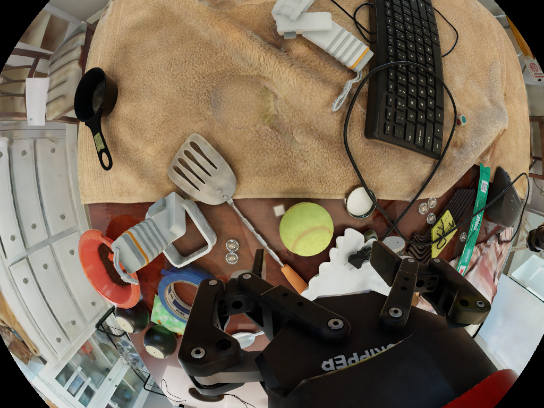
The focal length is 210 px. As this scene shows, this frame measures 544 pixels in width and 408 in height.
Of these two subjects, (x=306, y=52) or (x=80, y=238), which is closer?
(x=306, y=52)

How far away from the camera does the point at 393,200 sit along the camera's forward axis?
26.4 centimetres

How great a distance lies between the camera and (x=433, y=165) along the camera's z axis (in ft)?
0.778

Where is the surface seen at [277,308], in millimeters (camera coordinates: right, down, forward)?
(2, 45, 82)

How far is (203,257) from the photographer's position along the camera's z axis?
0.950 feet

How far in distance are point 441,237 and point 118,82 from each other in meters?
0.563

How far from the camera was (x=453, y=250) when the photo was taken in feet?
0.925

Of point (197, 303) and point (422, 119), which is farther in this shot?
point (422, 119)

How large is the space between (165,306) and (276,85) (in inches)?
14.36

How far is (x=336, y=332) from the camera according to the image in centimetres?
6.1

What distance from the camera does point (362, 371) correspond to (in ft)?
0.104

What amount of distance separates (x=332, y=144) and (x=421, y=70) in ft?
0.602

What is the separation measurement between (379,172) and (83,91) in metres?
0.469

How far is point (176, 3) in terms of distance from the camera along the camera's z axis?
0.186 meters

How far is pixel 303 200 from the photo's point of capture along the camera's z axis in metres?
0.267

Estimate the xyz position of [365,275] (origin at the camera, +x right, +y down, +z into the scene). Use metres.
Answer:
(0.144, 0.110, 0.284)

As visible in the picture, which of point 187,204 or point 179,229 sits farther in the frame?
point 187,204
